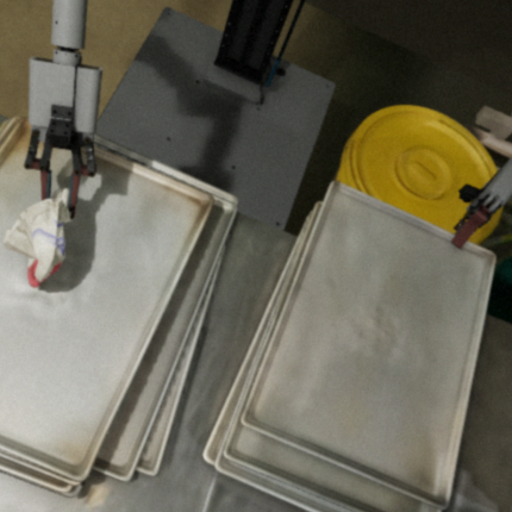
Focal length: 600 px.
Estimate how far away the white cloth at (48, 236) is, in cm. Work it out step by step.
True span ≈ 8.3 cm
Edges: (29, 206), (64, 259)
Span in pixels = √((64 − 29)² + (259 − 206)²) = 64 px
Distance from the camera = focal length × true span ÷ span in pixels = 600 × 8.3 ÷ 64 = 77.8 cm
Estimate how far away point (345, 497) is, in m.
0.852
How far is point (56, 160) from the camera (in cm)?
91.5
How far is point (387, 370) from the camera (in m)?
0.938
